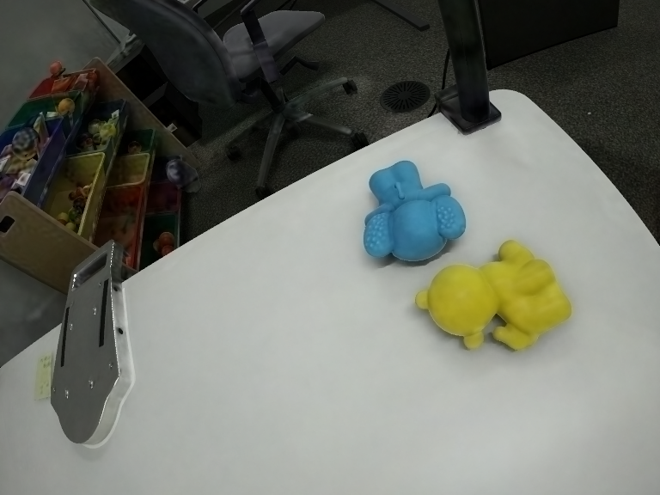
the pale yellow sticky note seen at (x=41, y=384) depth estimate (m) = 0.385
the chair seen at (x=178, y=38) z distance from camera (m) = 0.878
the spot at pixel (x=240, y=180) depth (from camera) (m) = 1.435
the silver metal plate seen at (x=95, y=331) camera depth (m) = 0.347
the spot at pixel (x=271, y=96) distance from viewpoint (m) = 1.213
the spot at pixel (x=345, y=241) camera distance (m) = 0.290
